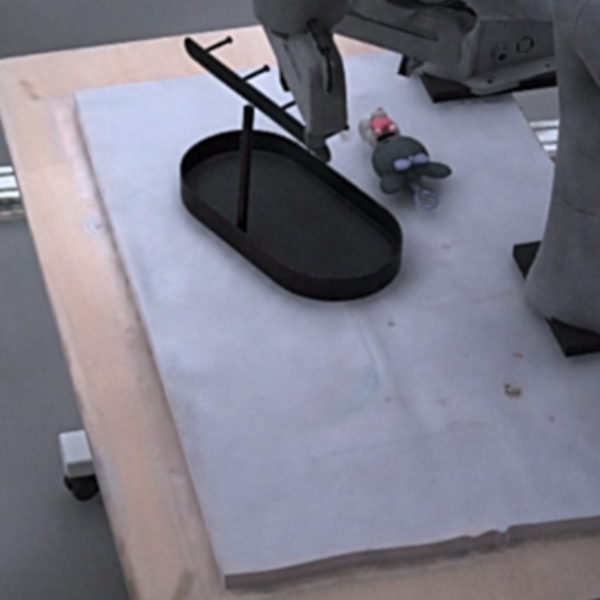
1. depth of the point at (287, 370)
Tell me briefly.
About 225 centimeters.
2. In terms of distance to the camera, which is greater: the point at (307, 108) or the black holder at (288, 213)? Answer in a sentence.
I'd go with the black holder at (288, 213).
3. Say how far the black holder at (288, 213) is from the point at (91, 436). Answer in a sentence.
I get 38 centimeters.
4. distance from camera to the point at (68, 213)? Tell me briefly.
Close to 248 centimeters.
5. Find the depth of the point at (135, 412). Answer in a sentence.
I'd say 223 centimeters.
